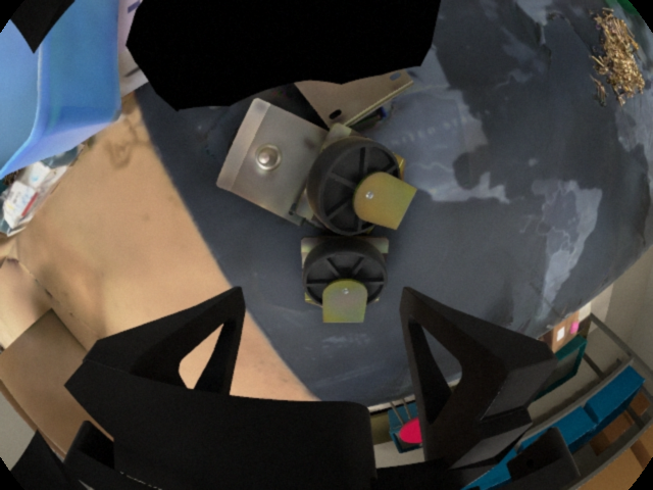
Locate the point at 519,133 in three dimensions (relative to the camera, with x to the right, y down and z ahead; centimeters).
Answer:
(13.4, -7.7, 14.1)

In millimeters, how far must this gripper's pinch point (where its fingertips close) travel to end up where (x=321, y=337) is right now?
88

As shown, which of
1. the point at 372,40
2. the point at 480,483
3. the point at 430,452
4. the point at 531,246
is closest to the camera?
the point at 372,40

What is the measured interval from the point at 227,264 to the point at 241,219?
0.115ft

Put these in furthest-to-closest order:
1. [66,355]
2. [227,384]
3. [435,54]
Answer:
[66,355], [435,54], [227,384]

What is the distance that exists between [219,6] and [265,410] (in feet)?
0.178

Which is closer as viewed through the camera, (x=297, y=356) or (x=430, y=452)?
(x=430, y=452)

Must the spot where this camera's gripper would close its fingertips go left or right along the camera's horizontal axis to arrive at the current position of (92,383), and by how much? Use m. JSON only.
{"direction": "left", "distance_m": 0.051}

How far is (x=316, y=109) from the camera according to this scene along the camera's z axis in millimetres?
121

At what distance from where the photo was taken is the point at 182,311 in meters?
0.080

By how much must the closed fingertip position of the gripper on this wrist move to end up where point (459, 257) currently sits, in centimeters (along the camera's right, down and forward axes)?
(9.6, -1.6, 5.0)

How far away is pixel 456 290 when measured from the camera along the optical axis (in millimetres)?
183

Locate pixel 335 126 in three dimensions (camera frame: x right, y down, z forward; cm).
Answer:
(0.4, -5.8, 12.1)

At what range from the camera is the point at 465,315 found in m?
0.077

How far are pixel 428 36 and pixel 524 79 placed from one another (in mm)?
204

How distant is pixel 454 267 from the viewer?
177 millimetres

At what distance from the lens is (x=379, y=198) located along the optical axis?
5.06 inches

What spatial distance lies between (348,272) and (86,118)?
0.499 ft

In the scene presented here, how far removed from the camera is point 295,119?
0.124m

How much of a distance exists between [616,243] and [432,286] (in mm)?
241

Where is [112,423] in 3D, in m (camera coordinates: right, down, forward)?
(-0.044, 0.037, 0.034)

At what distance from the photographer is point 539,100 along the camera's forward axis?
130mm

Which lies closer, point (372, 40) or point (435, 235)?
point (372, 40)

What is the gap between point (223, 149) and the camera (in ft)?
0.492

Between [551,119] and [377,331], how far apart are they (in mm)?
214

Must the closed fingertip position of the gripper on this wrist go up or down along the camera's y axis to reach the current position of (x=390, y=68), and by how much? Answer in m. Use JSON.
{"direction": "up", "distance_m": 0.036}

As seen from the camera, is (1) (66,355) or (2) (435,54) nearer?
(2) (435,54)
